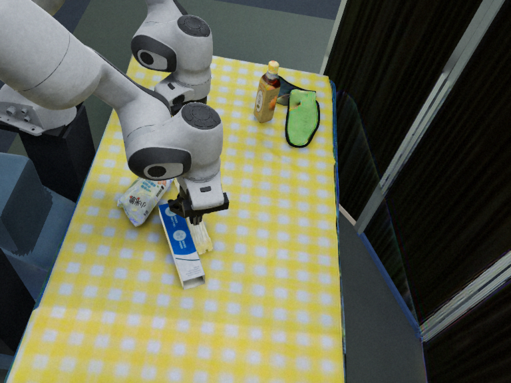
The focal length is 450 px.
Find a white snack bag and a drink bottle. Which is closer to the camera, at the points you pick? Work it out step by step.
White snack bag: at (142, 195), depth ≈ 114.8 cm
Drink bottle: at (261, 112), depth ≈ 136.7 cm
Depths: 114.8 < 136.7
Closer: white snack bag
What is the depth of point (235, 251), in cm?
112.9
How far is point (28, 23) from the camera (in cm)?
55.4
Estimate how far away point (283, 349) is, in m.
1.000
